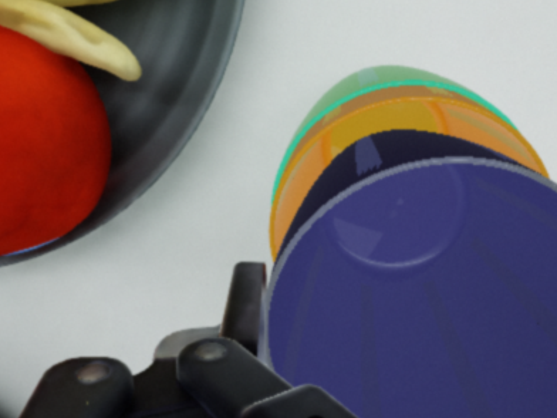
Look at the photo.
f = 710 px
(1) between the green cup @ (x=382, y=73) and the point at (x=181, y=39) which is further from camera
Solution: the point at (x=181, y=39)
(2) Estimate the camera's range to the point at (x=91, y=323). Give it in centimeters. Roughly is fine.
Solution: approx. 32 cm
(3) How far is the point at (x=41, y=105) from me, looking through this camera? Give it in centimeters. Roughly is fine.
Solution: approx. 22 cm
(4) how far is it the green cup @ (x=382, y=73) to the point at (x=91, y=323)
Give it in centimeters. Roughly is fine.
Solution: approx. 18 cm
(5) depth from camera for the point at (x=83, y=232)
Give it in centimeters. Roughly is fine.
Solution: approx. 26 cm
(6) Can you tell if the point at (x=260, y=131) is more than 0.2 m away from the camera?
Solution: yes
